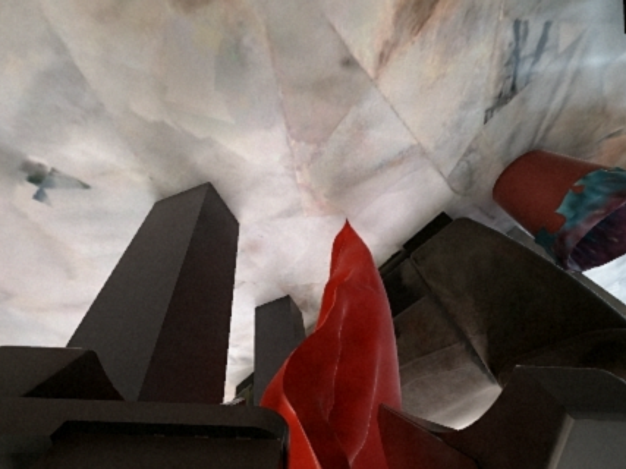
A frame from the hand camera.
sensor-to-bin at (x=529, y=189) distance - 63.7 centimetres
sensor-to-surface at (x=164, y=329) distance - 30.0 centimetres
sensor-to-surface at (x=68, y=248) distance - 64.4 centimetres
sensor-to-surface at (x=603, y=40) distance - 53.5 centimetres
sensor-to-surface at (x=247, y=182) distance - 61.2 centimetres
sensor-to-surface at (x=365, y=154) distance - 61.8 centimetres
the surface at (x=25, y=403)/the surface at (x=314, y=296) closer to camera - The surface at (x=25, y=403)
